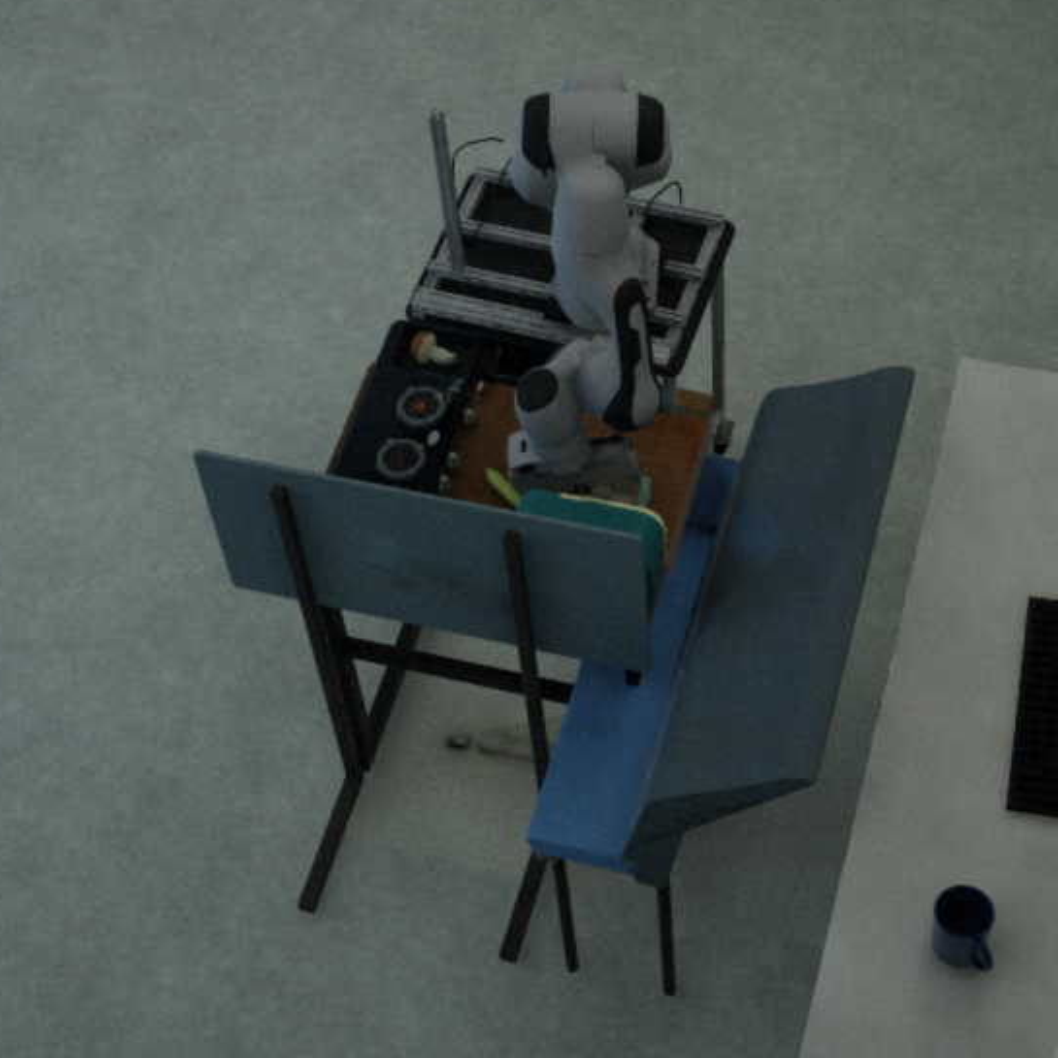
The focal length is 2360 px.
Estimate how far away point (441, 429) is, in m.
3.832
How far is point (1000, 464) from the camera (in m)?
3.697
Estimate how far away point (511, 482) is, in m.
3.683
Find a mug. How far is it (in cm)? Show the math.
Position in the image: (969, 919)
Opposite edges: (961, 968), (964, 885)
Span in the image = √((964 - 961)² + (968 - 885)²) = 83 px
Actual span ≈ 11.4 cm
Distance from the camera = focal length × actual span / span in the image = 2360 × 11.4 / 83 = 324.1 cm
